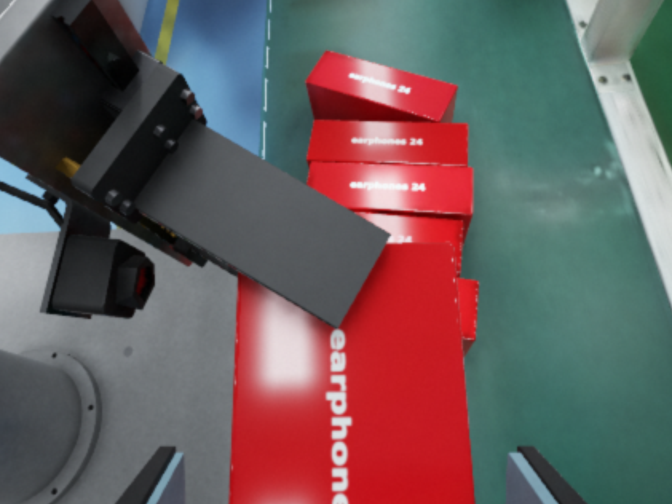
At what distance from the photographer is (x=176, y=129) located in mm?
125

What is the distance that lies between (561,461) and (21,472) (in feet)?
1.61

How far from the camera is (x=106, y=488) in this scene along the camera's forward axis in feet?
1.68

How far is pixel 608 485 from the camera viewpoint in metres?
0.30

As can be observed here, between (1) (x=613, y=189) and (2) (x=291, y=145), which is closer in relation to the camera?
(1) (x=613, y=189)

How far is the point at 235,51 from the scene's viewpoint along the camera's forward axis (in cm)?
137.4

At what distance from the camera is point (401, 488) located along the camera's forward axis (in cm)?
12.1

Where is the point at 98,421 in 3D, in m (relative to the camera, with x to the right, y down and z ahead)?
(-0.276, 0.197, 0.535)

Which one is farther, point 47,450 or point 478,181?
point 47,450

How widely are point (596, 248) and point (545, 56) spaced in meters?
0.21

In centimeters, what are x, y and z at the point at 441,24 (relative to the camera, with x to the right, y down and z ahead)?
(11.3, -24.4, 49.0)

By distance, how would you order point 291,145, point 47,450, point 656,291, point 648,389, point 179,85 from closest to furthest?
point 179,85 < point 648,389 < point 656,291 < point 291,145 < point 47,450

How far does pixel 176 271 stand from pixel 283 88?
28.6cm

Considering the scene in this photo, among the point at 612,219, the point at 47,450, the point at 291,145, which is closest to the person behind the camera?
the point at 612,219

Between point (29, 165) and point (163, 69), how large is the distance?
3.9 centimetres

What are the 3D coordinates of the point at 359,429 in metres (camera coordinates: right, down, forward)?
(0.006, 0.047, 0.124)

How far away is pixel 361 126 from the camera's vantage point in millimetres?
365

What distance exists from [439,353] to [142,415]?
1.669 feet

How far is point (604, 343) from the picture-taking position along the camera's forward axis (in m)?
0.34

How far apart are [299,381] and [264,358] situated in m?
0.01

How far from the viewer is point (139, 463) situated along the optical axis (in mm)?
517

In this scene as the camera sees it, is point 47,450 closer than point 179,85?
No

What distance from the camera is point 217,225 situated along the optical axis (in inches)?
4.94
